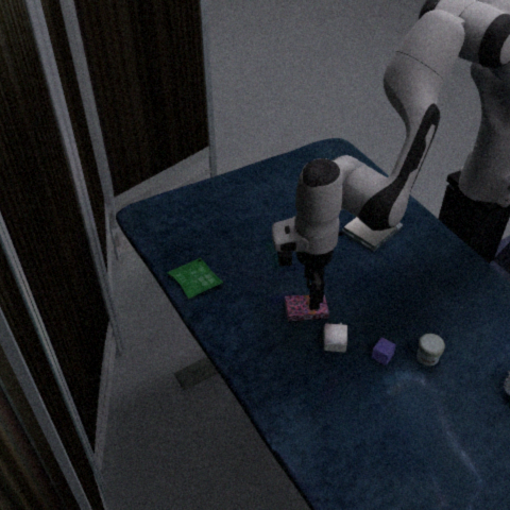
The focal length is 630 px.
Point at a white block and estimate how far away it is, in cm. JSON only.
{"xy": [336, 340], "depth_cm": 134.6}
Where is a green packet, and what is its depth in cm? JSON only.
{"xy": [196, 281], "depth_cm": 145.7}
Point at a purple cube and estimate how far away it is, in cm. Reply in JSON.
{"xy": [384, 349], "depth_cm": 133.1}
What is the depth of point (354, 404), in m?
1.271
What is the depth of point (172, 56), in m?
2.161
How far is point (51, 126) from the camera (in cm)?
147.2
